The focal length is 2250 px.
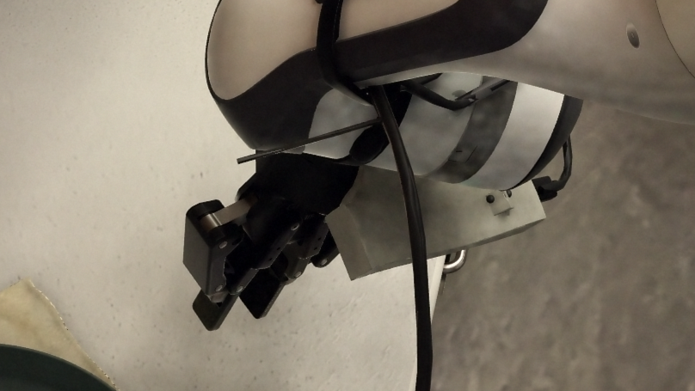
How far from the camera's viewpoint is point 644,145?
2.58 meters

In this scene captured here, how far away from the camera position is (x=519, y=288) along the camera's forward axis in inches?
96.79

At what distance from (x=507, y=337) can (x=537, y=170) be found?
1.34 metres

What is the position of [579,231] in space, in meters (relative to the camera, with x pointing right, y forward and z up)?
(0.259, 2.505, -0.040)

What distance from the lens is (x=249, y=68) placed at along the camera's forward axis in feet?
3.40

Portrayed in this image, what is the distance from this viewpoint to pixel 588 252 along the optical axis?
98.07 inches

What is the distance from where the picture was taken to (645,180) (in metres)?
2.55

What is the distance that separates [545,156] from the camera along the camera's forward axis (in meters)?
1.09

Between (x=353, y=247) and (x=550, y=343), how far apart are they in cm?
128.6

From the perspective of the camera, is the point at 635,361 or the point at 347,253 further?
the point at 635,361

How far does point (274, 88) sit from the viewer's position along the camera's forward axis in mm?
1025

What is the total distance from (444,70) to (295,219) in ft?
1.06

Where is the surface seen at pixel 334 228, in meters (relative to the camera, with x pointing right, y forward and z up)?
(-0.007, 1.171, -0.017)

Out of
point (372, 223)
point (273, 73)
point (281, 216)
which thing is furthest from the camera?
point (281, 216)

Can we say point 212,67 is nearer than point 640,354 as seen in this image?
Yes

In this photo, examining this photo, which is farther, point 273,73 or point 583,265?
point 583,265

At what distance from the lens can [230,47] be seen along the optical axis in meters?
1.05

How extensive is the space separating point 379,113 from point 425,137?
80 millimetres

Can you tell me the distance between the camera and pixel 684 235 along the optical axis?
251.3 cm

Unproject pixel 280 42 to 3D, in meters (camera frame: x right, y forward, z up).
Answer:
(-0.030, 1.021, 0.070)

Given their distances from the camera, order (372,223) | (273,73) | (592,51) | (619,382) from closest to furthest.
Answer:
1. (592,51)
2. (273,73)
3. (372,223)
4. (619,382)

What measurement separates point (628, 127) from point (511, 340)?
32.6 cm

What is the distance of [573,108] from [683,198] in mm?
1477
